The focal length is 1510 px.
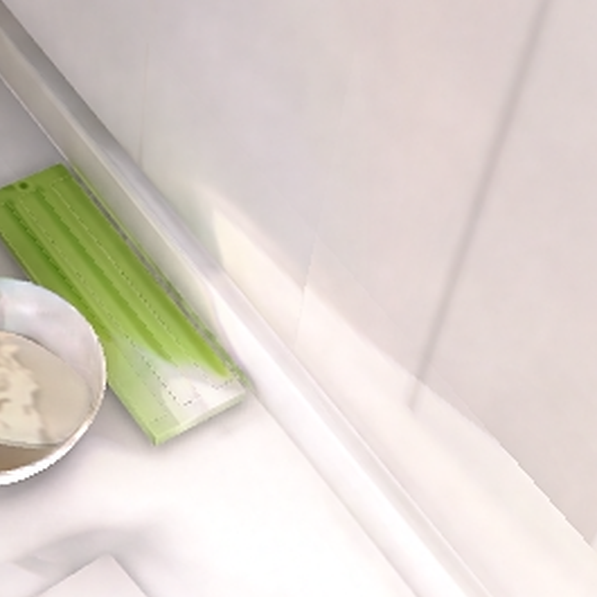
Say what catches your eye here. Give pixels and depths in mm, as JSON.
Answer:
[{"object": "flat green slab", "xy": [158, 336], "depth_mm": 1056}]

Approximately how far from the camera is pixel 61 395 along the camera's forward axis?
0.95 metres

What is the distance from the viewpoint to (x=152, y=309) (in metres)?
1.07

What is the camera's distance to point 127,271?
108.7 centimetres

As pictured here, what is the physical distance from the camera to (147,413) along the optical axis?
1.01 m

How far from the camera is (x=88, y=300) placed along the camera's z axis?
1067mm

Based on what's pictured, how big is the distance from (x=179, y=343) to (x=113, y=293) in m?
0.06

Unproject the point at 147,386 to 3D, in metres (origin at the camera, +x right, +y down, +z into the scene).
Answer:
(-0.104, 0.060, 1.029)

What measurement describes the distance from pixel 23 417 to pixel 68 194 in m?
0.24

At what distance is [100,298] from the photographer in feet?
3.51

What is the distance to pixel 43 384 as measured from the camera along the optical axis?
0.96 meters

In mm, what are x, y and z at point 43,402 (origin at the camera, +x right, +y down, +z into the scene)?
(-161, 66, 948)

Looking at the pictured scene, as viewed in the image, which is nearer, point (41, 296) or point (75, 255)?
point (41, 296)

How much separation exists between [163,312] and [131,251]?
0.199 ft

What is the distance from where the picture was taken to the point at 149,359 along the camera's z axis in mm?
1041

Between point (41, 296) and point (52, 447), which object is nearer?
point (52, 447)

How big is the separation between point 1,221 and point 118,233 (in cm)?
8.6
